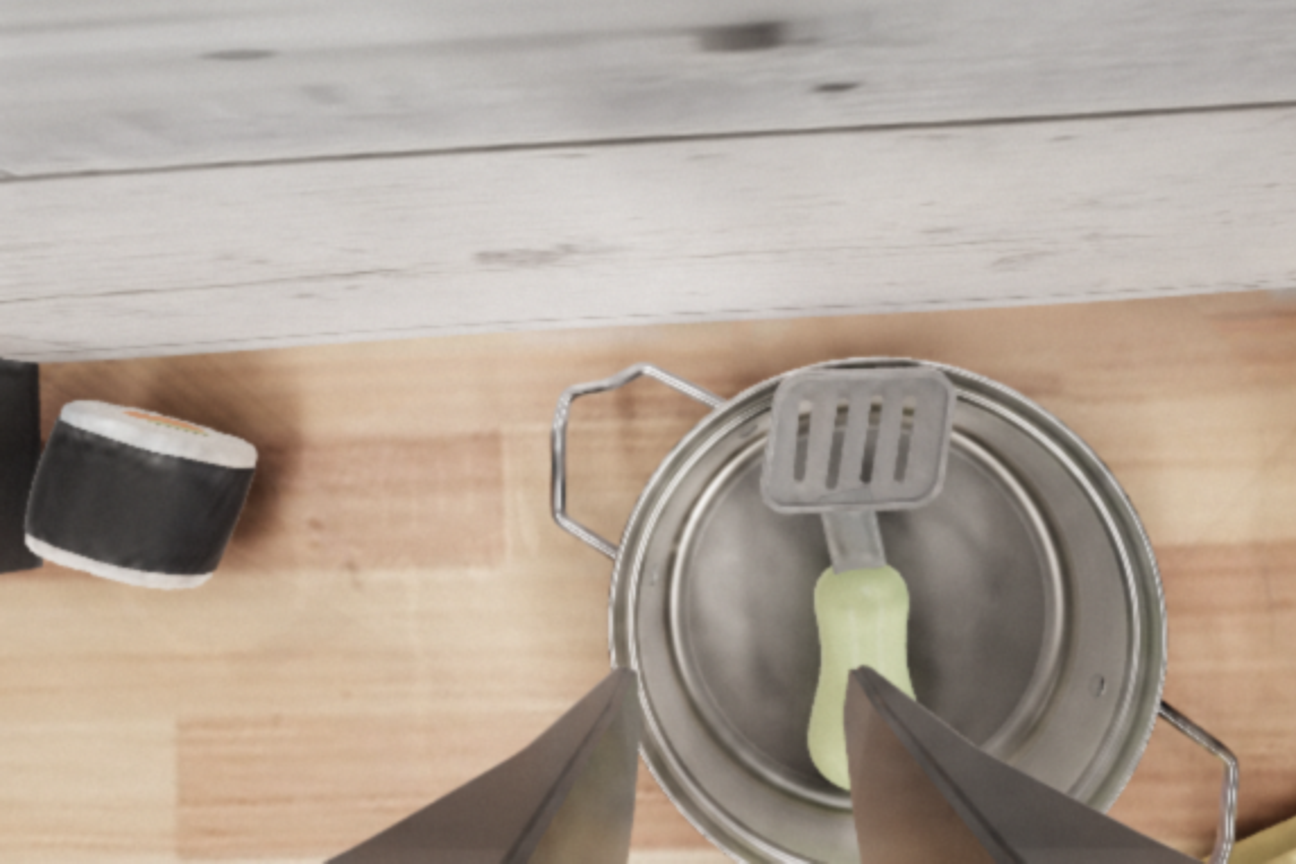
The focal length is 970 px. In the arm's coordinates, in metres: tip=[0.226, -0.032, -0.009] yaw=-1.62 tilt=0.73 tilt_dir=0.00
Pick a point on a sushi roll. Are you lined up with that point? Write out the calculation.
Sushi roll: at (175, 500)
Spot straight below the gripper: (751, 608)
Offset right in the picture ≈ -0.107 m
Offset up in the picture ≈ 0.024 m
Picture right, in the arm's axes = (cos(yaw), sin(yaw)) = (cos(-1.62), sin(-1.62)) = (-0.049, -0.999)
Picture up, in the arm's axes = (-sin(yaw), cos(yaw)) = (0.999, -0.049)
Move = offset right × picture right + offset up × picture up = -0.107 × (-0.049, -0.999) + 0.024 × (0.999, -0.049) = (0.029, 0.106) m
New position = tip + move = (0.226, -0.032) + (0.029, 0.106) = (0.255, 0.074) m
Distance to move = √(0.029² + 0.106²) = 0.110 m
Lined up (within 0.02 m)? 0.110 ≥ 0.02, so no
